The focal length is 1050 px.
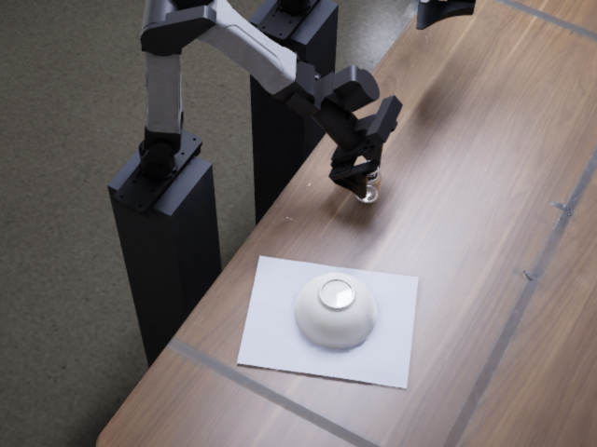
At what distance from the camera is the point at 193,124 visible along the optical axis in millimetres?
3160

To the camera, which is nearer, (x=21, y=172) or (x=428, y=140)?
(x=428, y=140)

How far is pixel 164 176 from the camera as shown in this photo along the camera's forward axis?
191.0 cm

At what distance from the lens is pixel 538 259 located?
184.8cm

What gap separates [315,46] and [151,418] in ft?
2.990

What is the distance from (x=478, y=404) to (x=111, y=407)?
1214mm

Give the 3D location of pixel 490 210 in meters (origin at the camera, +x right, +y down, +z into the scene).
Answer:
(0.348, -0.023, 1.908)

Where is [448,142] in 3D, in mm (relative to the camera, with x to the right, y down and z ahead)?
(285, -155, 2002)

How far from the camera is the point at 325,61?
90.56 inches

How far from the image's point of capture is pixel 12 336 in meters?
2.733

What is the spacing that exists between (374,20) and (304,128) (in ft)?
3.844

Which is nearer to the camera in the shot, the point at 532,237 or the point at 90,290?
the point at 532,237

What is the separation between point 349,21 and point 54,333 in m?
1.416

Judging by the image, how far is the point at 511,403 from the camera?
168.7cm

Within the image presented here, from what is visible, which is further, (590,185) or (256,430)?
(590,185)

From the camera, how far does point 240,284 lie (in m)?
1.811

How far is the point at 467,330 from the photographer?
69.45 inches
